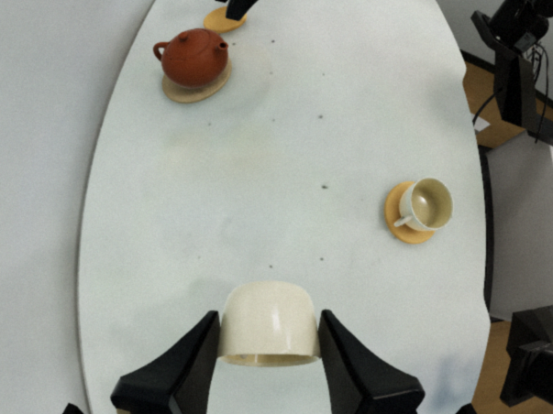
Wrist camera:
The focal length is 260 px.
(1) Quick one: depth of pixel (378, 162)?
A. 19 centimetres
B. 29 centimetres
Solution: B.
(2) Quick one: depth of the brown teapot at (175, 71)?
A. 16 centimetres
B. 6 centimetres
C. 9 centimetres
D. 27 centimetres
Solution: D.
(3) Quick one: depth of the teapot lid at (188, 38)?
A. 15 centimetres
B. 25 centimetres
C. 43 centimetres
Solution: B.
(4) Quick one: depth of pixel (194, 227)?
A. 29 centimetres
B. 56 centimetres
Solution: A.
(5) Quick one: depth of pixel (2, 196)?
A. 17 centimetres
B. 63 centimetres
C. 32 centimetres
Solution: A.
(6) Quick one: depth of pixel (110, 41)?
A. 79 centimetres
B. 126 centimetres
C. 31 centimetres
D. 49 centimetres
Solution: C.
(7) What's the length of the vector from pixel (2, 196) to the brown teapot at (175, 71)?
A. 12 centimetres
B. 5 centimetres
C. 25 centimetres
D. 3 centimetres
Solution: C.
(8) Is pixel (224, 273) or pixel (450, 38) the nearer one?
A. pixel (224, 273)
B. pixel (450, 38)
Solution: A.
